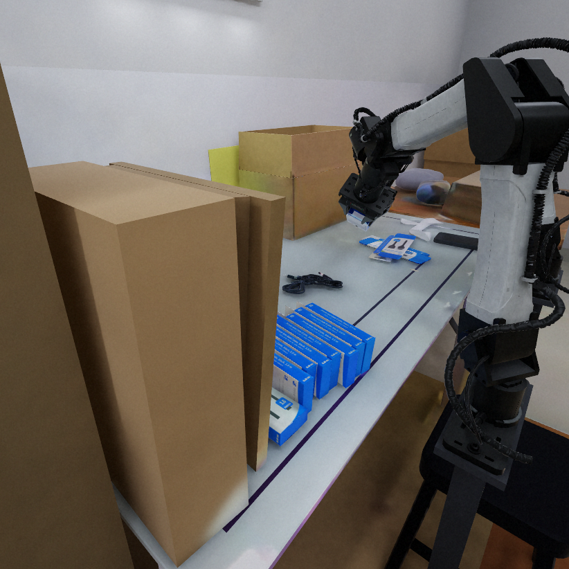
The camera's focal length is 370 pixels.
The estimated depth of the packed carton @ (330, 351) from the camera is 60.0 cm.
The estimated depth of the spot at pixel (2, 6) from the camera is 66.1 cm.
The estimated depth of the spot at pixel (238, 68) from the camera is 116.3 cm.
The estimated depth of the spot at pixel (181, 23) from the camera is 96.2 cm.
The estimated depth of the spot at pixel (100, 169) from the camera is 39.4 cm.
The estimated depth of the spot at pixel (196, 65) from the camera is 103.7 cm.
